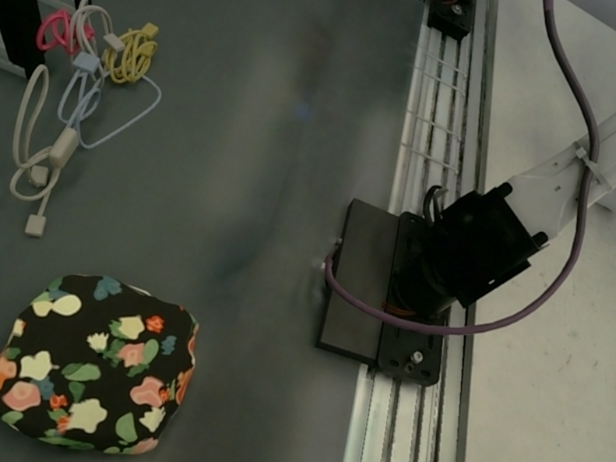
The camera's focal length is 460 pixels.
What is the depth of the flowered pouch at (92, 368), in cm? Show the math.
Real size ≈ 12.2 cm
Opposite edges: (59, 447), (129, 286)
Apparent size = √((129 - 59)² + (447 - 286)²) = 176 px
Distance = focal length × real size / apparent size = 460 × 12.2 / 176 = 31.9 cm
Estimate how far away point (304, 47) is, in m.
0.627
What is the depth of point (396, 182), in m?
0.593
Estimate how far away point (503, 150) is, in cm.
71.0
